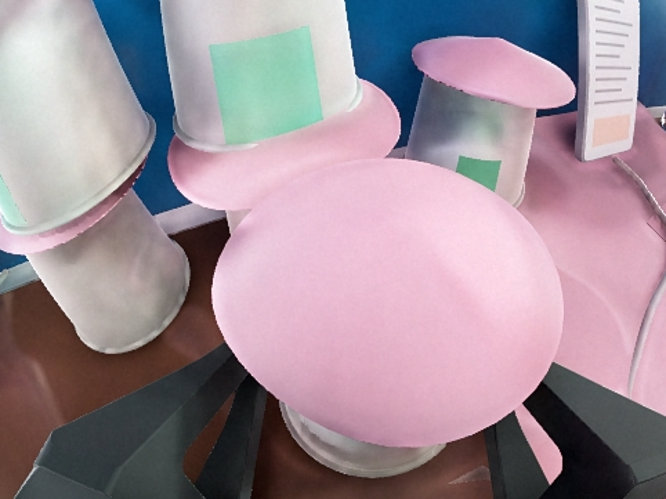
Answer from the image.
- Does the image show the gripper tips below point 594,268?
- Yes.
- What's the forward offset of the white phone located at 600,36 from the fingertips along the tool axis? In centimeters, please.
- Looks like 12.9 cm.
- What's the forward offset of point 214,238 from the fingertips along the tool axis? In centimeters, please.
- Looks like 7.1 cm.
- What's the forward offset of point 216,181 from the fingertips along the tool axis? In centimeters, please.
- Looks like 0.7 cm.
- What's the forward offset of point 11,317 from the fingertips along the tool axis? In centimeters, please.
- Looks like 1.4 cm.
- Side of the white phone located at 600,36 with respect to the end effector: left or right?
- Right, judging by the image.
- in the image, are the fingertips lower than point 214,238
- Yes.
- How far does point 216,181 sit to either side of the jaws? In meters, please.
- My estimate is 0.045 m left.
